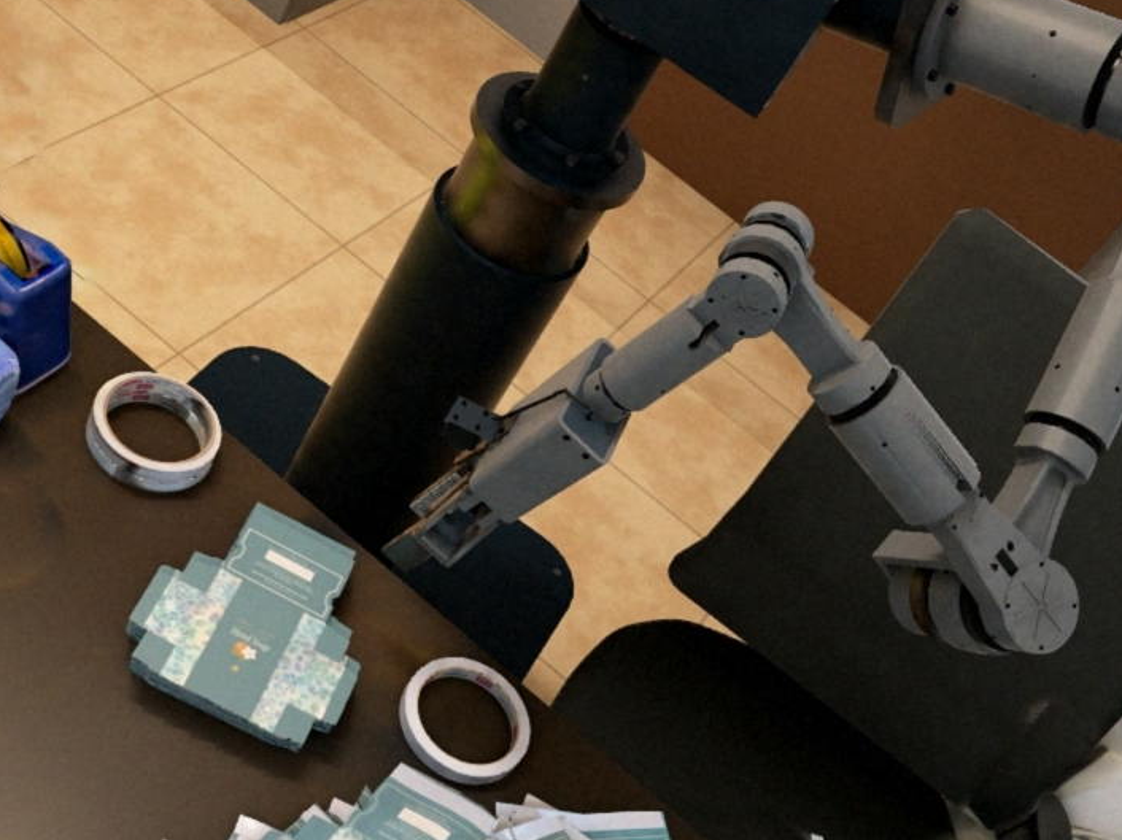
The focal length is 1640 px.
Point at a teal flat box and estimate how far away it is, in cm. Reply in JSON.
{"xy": [216, 635], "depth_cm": 108.6}
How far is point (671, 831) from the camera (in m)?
1.173
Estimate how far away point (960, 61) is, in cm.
118.3
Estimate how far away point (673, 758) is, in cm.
165.6
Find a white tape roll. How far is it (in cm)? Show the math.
Position in the image: (99, 424)
Endpoints: (95, 397), (214, 456)
Span in pixels = √((214 − 95)² + (456 − 397)²) = 133 px
Real span ≈ 9.6 cm
Depth = focal length × real span / span in pixels = 1640 × 9.6 / 133 = 118.4 cm
